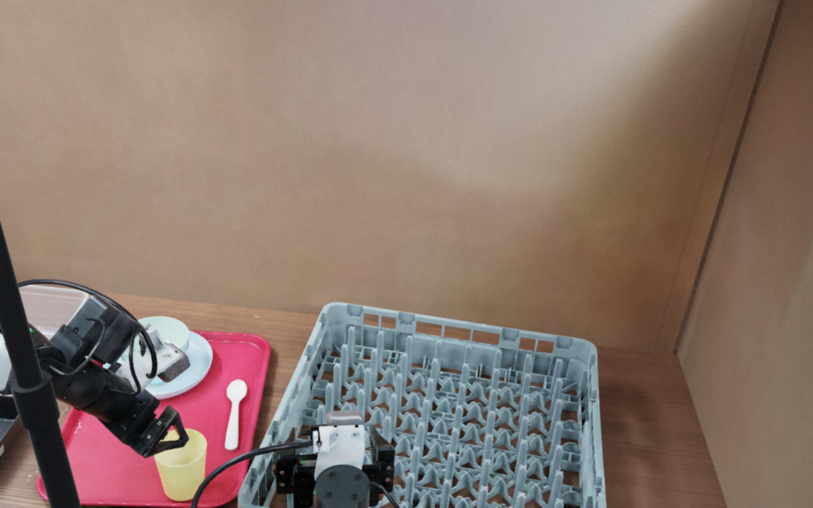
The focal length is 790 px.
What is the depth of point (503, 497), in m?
1.212
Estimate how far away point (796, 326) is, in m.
1.053
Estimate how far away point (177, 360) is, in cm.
103.2
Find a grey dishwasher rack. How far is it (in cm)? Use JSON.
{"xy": [505, 362], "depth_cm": 145.7}
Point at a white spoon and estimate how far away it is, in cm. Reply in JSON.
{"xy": [240, 392], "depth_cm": 136.0}
